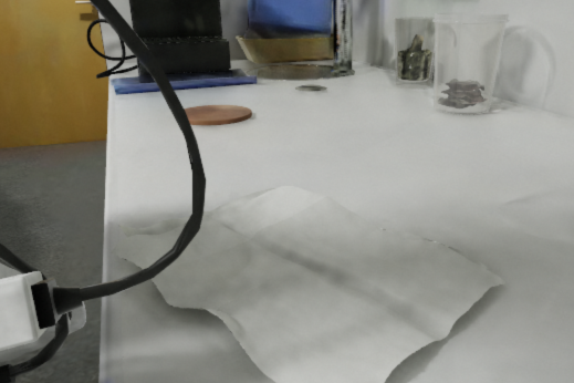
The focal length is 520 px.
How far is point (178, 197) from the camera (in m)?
0.446
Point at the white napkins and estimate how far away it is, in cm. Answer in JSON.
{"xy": [327, 307], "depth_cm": 27.6}
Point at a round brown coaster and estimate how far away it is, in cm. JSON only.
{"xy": [239, 115], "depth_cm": 70.8}
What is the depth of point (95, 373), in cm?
158.8
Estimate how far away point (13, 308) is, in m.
0.162
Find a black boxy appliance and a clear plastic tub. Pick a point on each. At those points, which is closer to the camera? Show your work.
Black boxy appliance: pixel (167, 41), depth: about 96.3 cm
Clear plastic tub: pixel (462, 62), depth: about 70.2 cm
Comparison: 70.2 < 96.3
Closer: clear plastic tub
